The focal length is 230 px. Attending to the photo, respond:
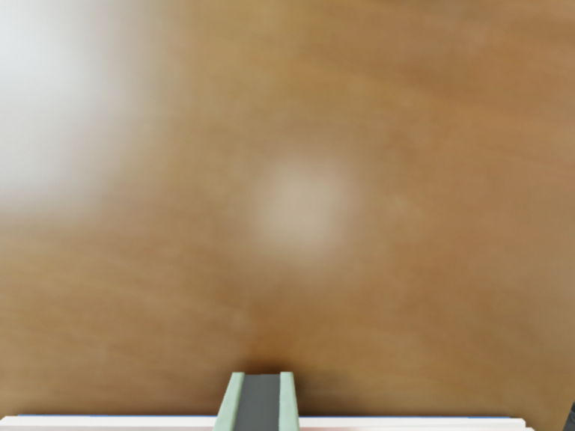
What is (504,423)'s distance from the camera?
0.094 m

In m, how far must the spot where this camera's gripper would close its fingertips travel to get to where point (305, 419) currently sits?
0.022

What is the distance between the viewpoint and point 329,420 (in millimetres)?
95

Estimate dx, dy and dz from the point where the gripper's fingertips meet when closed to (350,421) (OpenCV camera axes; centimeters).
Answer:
(3.5, 1.3, 0.6)

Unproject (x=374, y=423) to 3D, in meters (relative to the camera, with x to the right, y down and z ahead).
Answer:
(0.035, 0.084, 0.094)

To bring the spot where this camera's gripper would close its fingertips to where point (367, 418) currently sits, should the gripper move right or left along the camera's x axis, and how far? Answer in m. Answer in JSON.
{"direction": "right", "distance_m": 0.042}

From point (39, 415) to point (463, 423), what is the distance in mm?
176

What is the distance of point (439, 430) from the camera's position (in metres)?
0.091

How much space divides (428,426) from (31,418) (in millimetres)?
163

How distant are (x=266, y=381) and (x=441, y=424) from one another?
0.243 feet

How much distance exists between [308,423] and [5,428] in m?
0.121

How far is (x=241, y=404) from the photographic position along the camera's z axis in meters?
0.078

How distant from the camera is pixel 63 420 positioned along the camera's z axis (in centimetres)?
9.6

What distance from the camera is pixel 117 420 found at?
0.314 feet

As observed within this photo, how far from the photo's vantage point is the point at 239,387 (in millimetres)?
83

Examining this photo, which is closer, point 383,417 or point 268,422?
point 268,422

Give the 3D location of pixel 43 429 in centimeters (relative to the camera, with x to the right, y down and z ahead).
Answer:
(-9.7, 8.5, 9.2)

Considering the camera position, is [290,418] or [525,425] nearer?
[290,418]

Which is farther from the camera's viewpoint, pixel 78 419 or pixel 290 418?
pixel 78 419

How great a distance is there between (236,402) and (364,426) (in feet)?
0.180

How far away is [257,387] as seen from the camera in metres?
0.083

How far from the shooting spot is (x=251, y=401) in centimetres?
7.9

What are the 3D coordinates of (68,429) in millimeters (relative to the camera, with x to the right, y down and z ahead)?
(-87, 85, 92)
